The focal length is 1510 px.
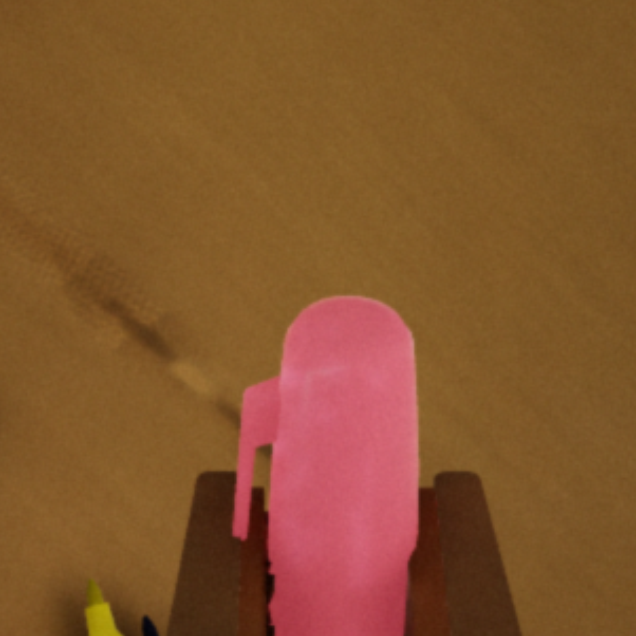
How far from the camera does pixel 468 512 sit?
0.138 metres

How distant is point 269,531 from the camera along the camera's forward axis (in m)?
0.136

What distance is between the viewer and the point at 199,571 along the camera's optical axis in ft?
0.434

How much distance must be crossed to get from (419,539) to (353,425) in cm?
1.9

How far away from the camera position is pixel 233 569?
0.434 feet

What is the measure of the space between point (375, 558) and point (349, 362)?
0.80 inches

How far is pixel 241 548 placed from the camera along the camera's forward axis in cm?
13.5

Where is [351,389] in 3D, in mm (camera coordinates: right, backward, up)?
(3, -120, -6)

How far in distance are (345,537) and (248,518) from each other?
0.010m

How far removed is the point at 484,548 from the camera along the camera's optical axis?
135 millimetres

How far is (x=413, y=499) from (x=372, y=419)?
0.012 meters

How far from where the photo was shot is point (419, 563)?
134 millimetres

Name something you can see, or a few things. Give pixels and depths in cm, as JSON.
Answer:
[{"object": "pink cap", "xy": [326, 495], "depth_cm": 12.6}]

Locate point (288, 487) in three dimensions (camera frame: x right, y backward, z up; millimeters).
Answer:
(-3, -129, -14)

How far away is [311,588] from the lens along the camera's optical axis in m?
0.133
